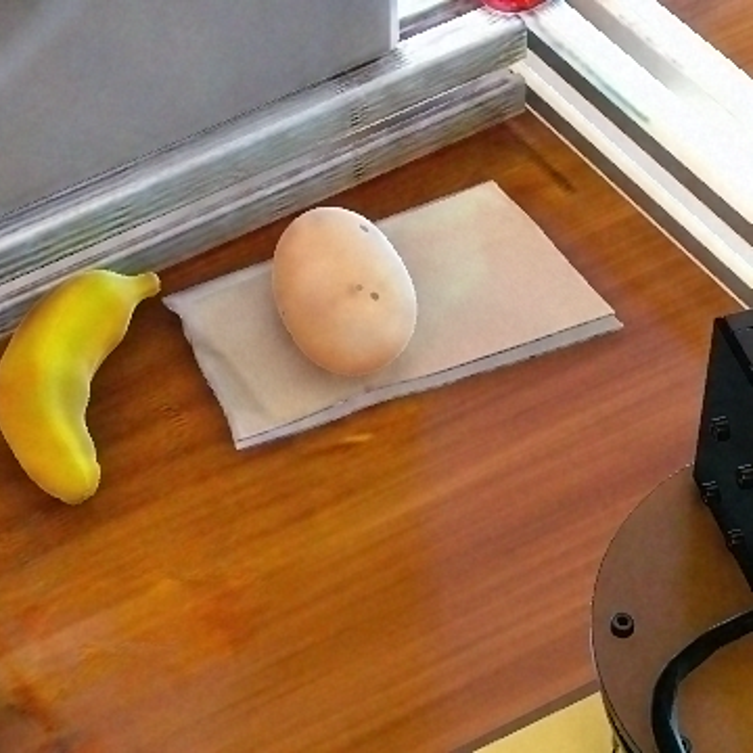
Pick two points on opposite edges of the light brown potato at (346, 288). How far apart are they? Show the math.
Physical size ≈ 4.0 cm
Edges: (284, 325), (399, 257)
Size in the image = √((399 − 284)² + (325 − 257)²) = 134 px
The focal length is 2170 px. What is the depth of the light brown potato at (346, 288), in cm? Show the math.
Depth = focal length × physical size / size in the image = 2170 × 4.0 / 134 = 64.8 cm
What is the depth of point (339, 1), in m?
0.671
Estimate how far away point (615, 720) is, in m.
0.400
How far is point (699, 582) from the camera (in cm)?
41.6
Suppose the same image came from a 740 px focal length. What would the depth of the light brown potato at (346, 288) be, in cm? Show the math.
Depth = focal length × physical size / size in the image = 740 × 4.0 / 134 = 22.1 cm
